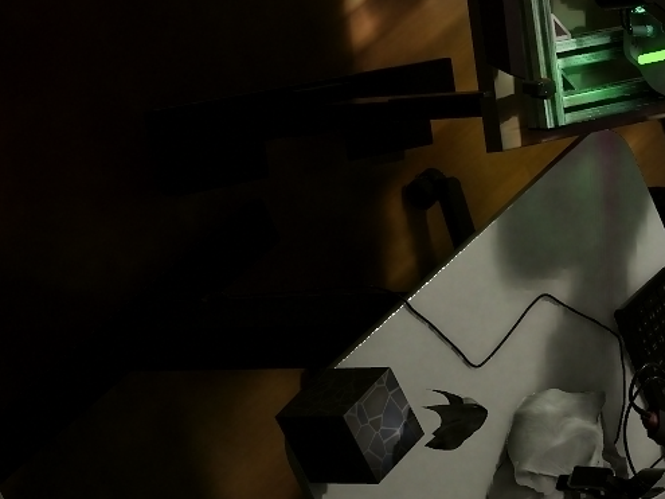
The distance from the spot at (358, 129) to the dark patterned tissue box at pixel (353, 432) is four feet.
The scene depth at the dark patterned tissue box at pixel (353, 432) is fifteen feet.
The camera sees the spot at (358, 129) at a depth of eighteen feet.
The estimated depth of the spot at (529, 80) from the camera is sixteen feet.
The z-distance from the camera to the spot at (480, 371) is sixteen feet.
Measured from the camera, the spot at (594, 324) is sixteen feet away.
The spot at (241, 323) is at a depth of seventeen feet.
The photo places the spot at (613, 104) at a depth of sixteen feet.
